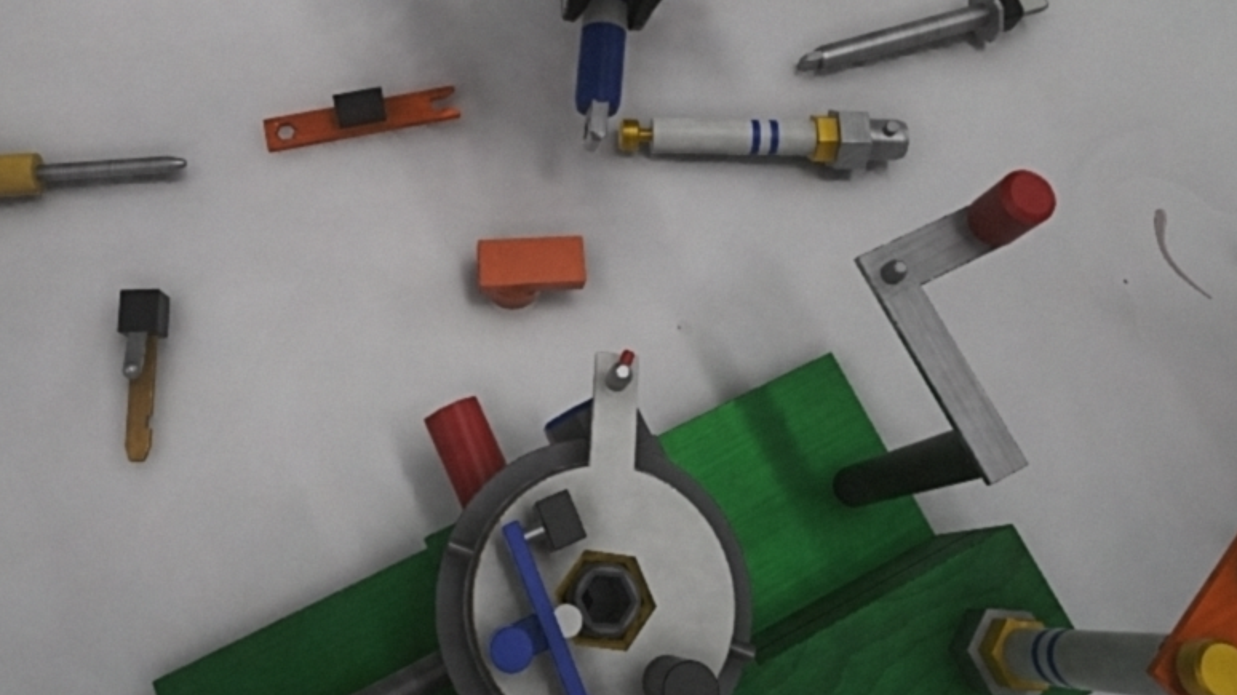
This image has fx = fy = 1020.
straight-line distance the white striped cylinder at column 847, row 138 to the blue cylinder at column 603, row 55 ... 0.10 meters.
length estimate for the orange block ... 0.04 meters.
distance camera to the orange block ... 0.35 meters.
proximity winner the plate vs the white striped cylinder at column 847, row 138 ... The plate.
